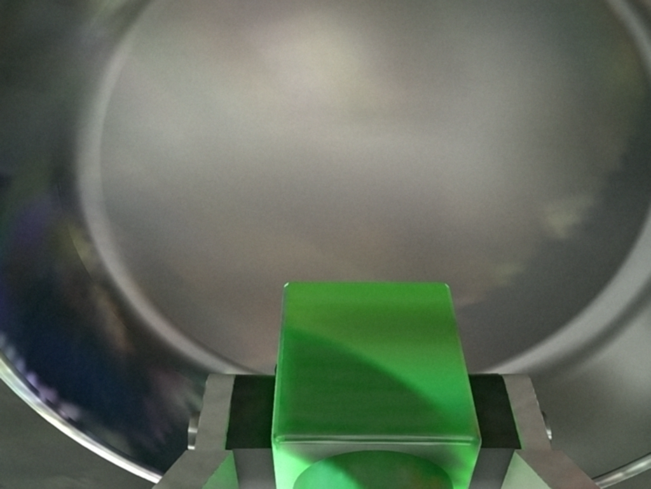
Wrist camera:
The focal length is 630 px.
Estimate, in the real 3D scene, the distance from pixel (16, 32) to pixel (91, 349). 107 mm
Depth reading at pixel (650, 461)? 207 mm
Estimate the distance that separates pixel (510, 191) and pixel (650, 461). 104 mm
How far is pixel (16, 32) from me, looking through this camera? 132 mm
Compute the depth of pixel (650, 340) in camera coordinates. 206 mm
Any idea how far pixel (9, 87) is from pixel (568, 156)? 143 mm
I'd like the distance from the camera to pixel (568, 156). 175 mm
